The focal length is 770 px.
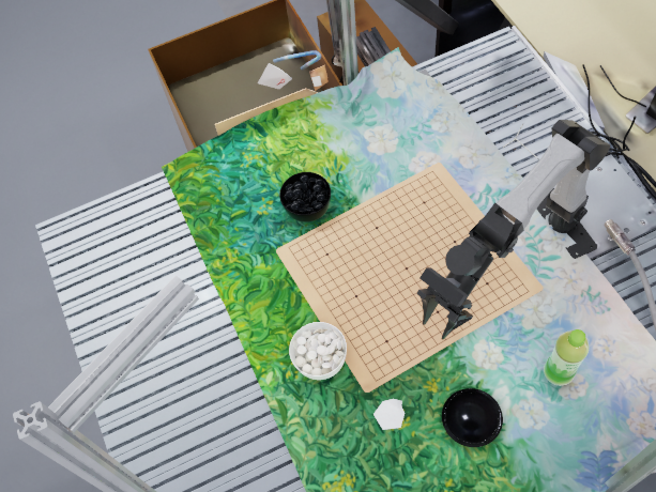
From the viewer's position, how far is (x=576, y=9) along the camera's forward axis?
7.602 ft

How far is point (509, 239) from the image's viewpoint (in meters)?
1.479

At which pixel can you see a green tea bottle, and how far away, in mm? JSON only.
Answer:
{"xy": [561, 374], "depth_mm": 1642}

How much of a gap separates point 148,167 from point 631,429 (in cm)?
203.9

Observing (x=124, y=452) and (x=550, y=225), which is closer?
(x=124, y=452)

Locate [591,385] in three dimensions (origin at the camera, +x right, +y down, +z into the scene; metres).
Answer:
(0.579, 0.307, 1.697)

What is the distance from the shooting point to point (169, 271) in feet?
6.284

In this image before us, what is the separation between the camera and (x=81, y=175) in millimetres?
3007

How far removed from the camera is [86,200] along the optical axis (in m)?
2.949

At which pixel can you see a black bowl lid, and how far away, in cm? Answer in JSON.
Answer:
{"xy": [479, 425], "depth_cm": 166.9}

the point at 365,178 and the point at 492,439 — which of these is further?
the point at 365,178

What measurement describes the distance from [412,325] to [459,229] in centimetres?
28.5

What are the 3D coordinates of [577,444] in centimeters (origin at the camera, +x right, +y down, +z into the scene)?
(52.9, 42.1, 163.8)

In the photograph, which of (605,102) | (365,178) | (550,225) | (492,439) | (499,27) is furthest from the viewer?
(499,27)

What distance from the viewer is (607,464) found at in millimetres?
1601

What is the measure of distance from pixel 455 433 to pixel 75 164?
2013mm

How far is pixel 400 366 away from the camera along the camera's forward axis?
5.735 feet

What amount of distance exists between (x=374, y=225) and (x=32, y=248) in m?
1.532

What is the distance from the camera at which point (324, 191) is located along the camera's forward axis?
1964 mm
